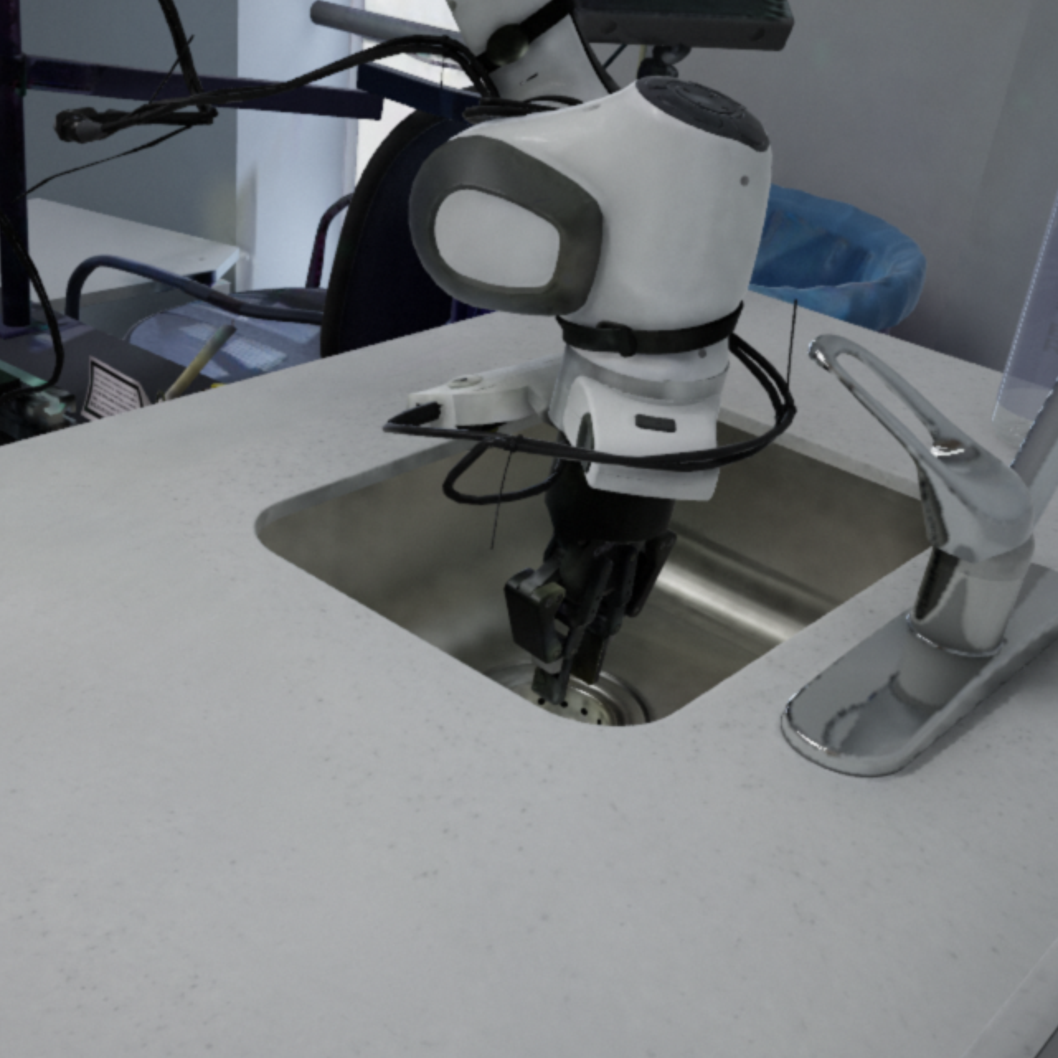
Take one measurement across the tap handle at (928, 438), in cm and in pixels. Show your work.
Actual size ≈ 10.9 cm
Endpoints: (874, 354), (1002, 552)
Size in pixels = √((1002 - 874)² + (552 - 354)²) = 236 px
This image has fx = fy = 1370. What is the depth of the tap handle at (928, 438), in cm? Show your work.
Depth = focal length × actual size / size in pixels = 1370 × 10.9 / 236 = 63.3 cm
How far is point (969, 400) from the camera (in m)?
1.001
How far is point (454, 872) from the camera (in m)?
0.514
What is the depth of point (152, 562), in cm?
69.3
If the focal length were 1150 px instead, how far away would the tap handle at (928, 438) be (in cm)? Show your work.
Depth = focal length × actual size / size in pixels = 1150 × 10.9 / 236 = 53.1 cm
